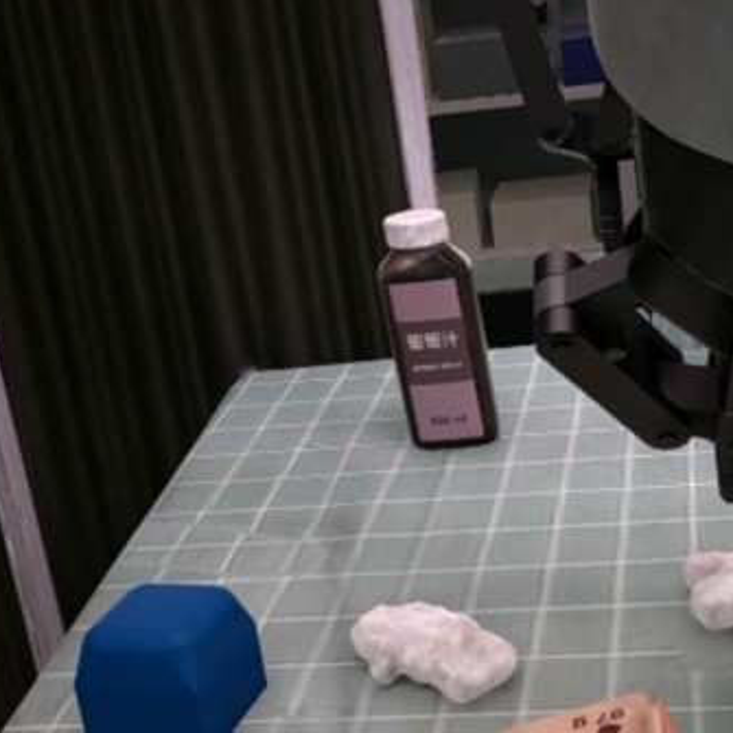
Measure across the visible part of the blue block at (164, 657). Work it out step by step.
Actual span ~ 8.8 cm
Endpoints: (78, 657), (262, 657)
Span in the image = 262 - 78 = 184 px
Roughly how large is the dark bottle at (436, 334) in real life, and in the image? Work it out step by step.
Actual span ~ 13.9 cm
Endpoints: (419, 247), (459, 448)
Span in the image = sqrt((459 - 419)**2 + (448 - 247)**2) = 205 px
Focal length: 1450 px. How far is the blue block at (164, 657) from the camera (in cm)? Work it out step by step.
Distance from the camera = focal length * actual span / span in the image = 1450 * 8.8 / 184 = 69.3 cm
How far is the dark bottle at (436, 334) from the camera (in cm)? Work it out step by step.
Distance from the camera = focal length * actual span / span in the image = 1450 * 13.9 / 205 = 98.3 cm
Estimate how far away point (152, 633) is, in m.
0.65
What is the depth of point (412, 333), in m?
0.94
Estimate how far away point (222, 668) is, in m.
0.66
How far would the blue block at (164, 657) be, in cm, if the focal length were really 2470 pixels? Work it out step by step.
Distance from the camera = focal length * actual span / span in the image = 2470 * 8.8 / 184 = 118.1 cm
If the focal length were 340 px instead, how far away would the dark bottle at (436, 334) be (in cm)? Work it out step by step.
Distance from the camera = focal length * actual span / span in the image = 340 * 13.9 / 205 = 23.1 cm
